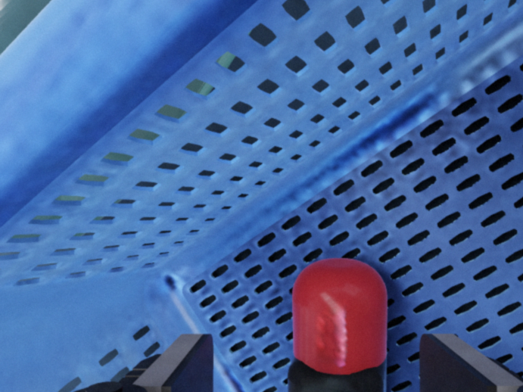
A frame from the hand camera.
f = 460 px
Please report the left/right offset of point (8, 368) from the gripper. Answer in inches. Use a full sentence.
Measured left/right from the fingertips, point (8, 368) sits 3.5 in to the left.
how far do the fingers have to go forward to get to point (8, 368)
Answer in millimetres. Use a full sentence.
For the fingertips to be even with point (8, 368), the arm must advance 29 mm.
